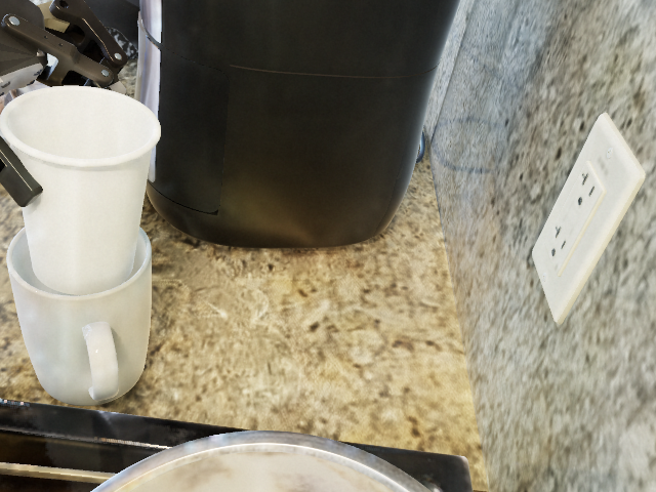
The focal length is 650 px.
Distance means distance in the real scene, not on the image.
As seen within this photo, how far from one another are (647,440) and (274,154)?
363 mm

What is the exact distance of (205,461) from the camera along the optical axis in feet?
1.130

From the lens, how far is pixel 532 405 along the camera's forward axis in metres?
0.433

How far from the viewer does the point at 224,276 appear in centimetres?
60.9

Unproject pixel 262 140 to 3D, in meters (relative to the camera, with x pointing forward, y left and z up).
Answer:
(0.549, 0.055, 0.089)

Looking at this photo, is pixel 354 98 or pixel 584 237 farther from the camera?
pixel 354 98

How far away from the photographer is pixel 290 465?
352 mm

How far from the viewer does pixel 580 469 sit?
361mm

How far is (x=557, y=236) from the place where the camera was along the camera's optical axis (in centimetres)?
41.6

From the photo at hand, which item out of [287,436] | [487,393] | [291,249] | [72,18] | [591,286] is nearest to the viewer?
[287,436]

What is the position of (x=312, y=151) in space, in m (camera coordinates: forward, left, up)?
(0.566, 0.014, 0.083)

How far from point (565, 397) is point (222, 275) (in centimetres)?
33.2

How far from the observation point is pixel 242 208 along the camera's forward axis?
1.952 feet

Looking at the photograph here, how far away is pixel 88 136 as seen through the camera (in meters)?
0.418

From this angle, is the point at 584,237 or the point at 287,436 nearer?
the point at 287,436

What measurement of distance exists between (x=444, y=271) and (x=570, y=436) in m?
0.306

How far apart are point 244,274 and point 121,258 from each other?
0.212 metres
